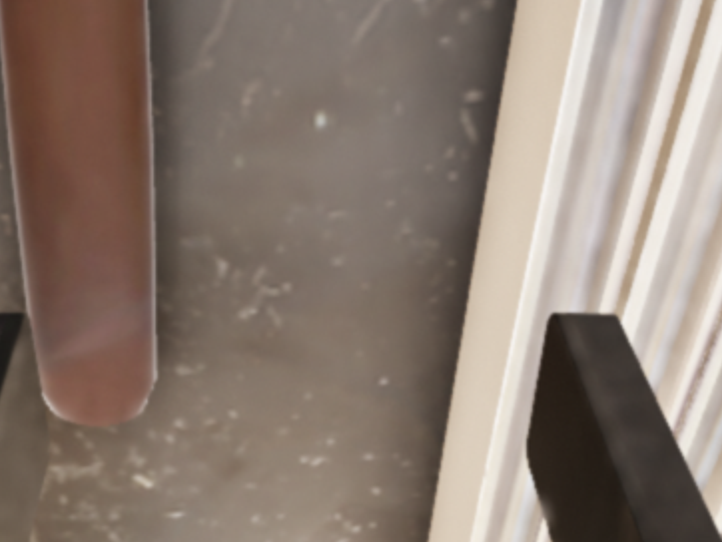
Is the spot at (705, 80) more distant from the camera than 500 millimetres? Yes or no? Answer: no
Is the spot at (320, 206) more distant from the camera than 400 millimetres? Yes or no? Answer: no
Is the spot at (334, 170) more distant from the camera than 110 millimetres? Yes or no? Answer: yes
